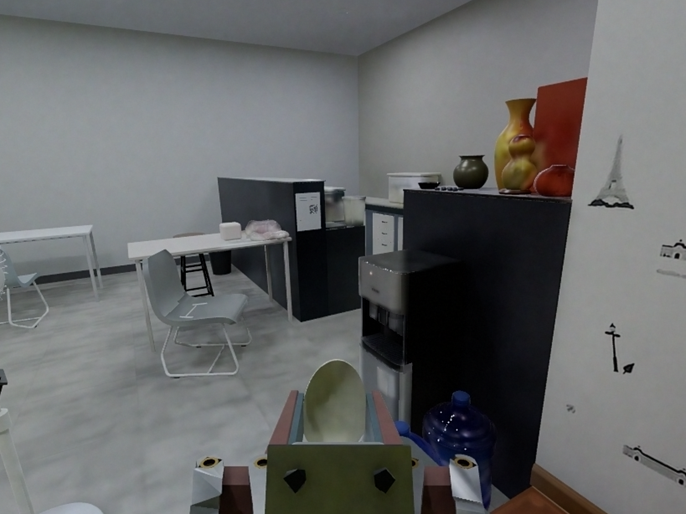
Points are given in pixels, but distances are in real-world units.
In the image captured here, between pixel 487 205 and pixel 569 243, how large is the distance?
1.061 ft

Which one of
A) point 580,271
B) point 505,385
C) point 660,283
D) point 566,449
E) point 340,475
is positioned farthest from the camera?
point 505,385

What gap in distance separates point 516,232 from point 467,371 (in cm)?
63.8

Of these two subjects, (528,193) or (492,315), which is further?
(492,315)

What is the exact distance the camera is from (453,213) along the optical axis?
1564 millimetres

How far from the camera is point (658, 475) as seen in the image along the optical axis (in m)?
1.040

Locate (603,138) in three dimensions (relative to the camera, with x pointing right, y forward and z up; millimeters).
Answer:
(706, 1069, 319)

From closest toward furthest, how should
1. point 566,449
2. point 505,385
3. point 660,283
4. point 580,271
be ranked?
point 660,283
point 580,271
point 566,449
point 505,385

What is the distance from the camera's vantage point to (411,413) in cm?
153.2

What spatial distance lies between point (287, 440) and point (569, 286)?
1.271 metres

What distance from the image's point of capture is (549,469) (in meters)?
1.326

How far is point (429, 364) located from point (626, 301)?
70.6cm

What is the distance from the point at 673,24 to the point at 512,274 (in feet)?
2.497

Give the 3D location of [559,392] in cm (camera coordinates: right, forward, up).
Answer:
(71.3, 126.4, -45.2)

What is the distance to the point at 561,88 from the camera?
4.258 feet

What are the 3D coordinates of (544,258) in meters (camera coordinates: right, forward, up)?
(0.647, 1.249, -0.008)

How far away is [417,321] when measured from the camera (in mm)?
1445

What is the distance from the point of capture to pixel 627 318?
106.5cm

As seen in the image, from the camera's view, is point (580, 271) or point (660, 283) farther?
point (580, 271)

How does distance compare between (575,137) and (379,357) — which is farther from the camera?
(379,357)

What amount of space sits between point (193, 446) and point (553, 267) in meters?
1.753

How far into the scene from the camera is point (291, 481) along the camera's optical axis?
6.6cm

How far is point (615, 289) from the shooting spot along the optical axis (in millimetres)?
1084
